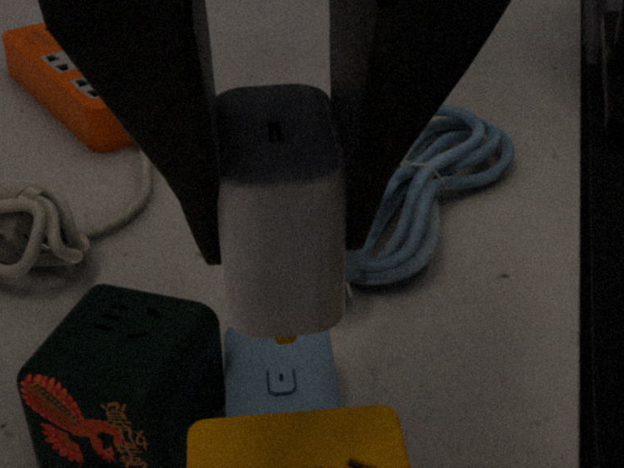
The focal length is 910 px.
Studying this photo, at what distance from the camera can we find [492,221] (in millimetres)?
502

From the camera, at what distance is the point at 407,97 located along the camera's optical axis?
0.561ft

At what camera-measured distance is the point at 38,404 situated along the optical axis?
0.325 meters

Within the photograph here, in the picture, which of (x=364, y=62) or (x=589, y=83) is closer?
(x=364, y=62)

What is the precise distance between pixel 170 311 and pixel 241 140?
163 millimetres

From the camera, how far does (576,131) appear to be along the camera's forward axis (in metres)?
0.591

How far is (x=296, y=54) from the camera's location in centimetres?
70.3

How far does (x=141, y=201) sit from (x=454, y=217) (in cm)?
17.6

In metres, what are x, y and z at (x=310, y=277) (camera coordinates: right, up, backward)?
(0.000, -0.009, -0.197)

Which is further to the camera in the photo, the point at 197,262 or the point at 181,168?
the point at 197,262

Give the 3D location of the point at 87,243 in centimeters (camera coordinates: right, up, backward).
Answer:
(-11.3, -0.5, -45.9)

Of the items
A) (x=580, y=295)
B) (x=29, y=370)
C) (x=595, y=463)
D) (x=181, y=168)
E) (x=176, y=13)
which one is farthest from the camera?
(x=580, y=295)

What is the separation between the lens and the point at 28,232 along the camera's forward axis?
0.457 meters

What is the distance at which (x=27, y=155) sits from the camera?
57.3cm

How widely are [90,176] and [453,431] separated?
286mm

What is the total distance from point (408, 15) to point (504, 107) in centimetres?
48.3

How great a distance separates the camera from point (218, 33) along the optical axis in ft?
2.433
